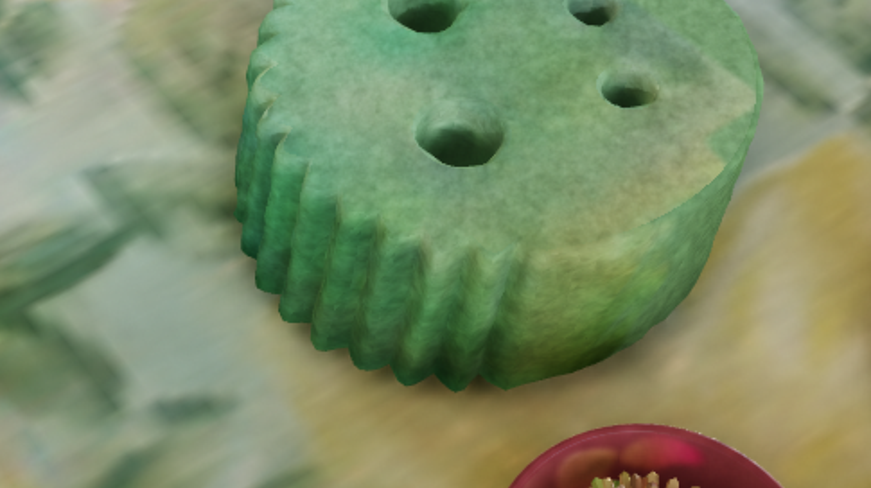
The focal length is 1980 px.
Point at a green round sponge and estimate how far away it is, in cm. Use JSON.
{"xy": [579, 171], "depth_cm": 35.0}
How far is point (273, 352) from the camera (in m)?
0.367
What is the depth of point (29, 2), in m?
0.432
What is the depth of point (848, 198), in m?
0.395
